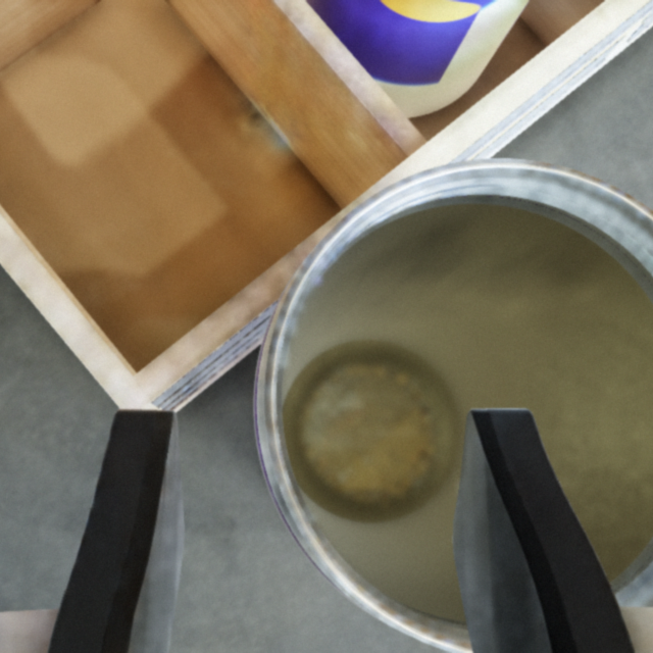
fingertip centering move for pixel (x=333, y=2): 0.4 in right, 0.7 in up
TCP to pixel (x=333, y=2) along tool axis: 7.2 in
